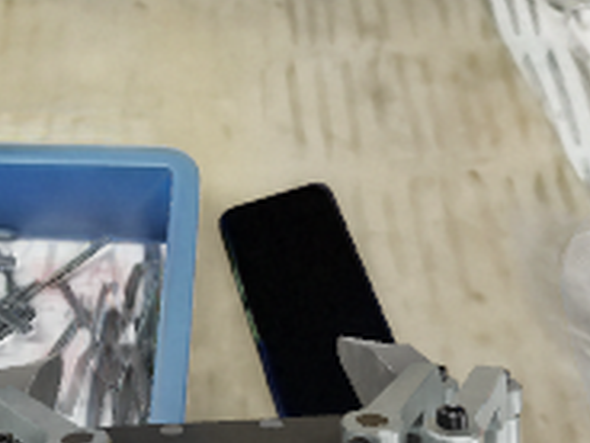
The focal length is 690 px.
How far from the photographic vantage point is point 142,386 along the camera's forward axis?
35.9 cm

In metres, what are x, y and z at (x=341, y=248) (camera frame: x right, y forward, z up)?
(0.025, 0.429, -0.016)

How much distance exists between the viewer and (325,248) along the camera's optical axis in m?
0.427

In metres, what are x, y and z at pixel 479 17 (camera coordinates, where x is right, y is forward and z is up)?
(0.139, 0.561, 0.161)

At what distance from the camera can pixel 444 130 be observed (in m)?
0.498

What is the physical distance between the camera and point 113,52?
1.637ft

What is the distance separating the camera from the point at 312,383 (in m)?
0.381

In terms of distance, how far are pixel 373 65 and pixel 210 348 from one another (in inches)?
9.92

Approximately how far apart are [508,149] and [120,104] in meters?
0.271

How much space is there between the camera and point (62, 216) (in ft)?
1.295

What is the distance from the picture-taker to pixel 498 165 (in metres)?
0.487

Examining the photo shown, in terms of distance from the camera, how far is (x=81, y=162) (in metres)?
0.358

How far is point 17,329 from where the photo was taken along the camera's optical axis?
361 millimetres

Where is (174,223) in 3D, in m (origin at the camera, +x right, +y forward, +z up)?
(-0.063, 0.344, -0.001)
